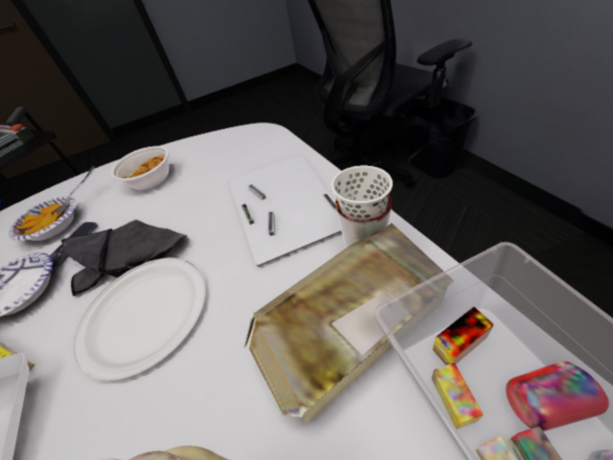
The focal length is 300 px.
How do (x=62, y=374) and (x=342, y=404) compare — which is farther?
(x=62, y=374)

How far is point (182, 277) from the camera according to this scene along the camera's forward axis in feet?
1.900

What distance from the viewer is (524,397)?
12.70 inches

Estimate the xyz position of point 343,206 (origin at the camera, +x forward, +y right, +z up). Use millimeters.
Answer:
(457, 56, 36)

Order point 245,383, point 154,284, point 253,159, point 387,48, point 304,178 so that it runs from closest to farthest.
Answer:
point 245,383
point 154,284
point 304,178
point 253,159
point 387,48

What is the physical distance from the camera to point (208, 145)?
3.049ft

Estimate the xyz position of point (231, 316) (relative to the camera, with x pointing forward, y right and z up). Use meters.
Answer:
(0.508, -0.122, -0.141)

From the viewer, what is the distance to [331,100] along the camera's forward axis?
1.508 metres

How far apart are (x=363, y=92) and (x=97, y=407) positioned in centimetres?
149.3

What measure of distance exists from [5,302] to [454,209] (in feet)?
5.606

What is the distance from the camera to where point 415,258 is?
1.441 feet

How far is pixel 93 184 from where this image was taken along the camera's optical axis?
88.5 cm

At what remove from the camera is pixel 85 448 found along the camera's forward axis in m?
0.414

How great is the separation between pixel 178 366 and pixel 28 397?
234 millimetres

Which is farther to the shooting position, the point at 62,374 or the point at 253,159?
the point at 253,159

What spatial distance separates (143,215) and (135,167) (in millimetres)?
203

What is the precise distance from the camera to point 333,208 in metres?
0.625
